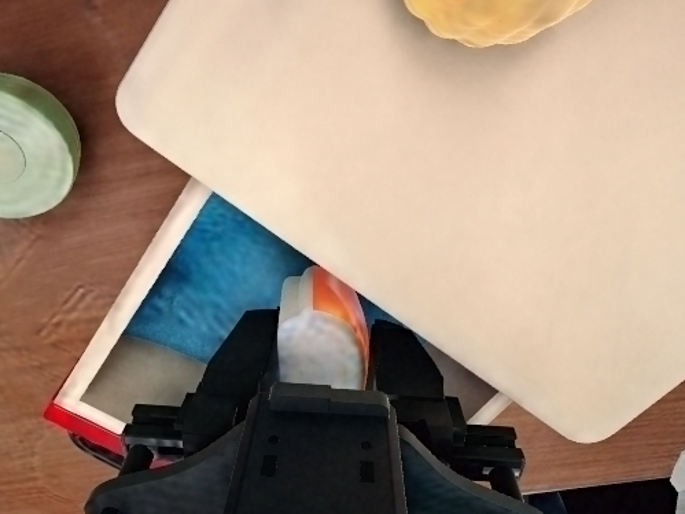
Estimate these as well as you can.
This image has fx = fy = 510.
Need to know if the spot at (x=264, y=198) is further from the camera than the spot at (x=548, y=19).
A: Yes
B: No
A: Yes
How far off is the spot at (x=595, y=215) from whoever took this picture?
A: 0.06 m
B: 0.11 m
B: 0.11 m
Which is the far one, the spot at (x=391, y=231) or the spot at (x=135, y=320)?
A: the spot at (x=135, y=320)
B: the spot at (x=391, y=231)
A: the spot at (x=135, y=320)
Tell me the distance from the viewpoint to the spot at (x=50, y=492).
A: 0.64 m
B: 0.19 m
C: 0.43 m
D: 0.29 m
D: 0.29 m
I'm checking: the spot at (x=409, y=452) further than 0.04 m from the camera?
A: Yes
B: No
A: Yes
